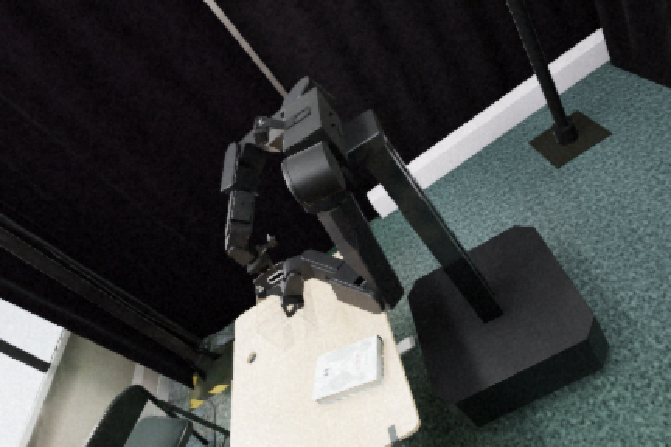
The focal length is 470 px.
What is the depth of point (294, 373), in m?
1.497
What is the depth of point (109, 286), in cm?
253.3
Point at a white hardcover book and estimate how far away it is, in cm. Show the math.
Location: (336, 365)
Edges: (313, 382), (383, 359)
Apparent span = sqrt((383 - 313)^2 + (382 - 359)^2) = 74 px
Actual span ≈ 22.1 cm
Distance from the camera = focal length * actual span / apparent span = 470 * 22.1 / 74 = 140.4 cm
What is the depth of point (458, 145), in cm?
280.3
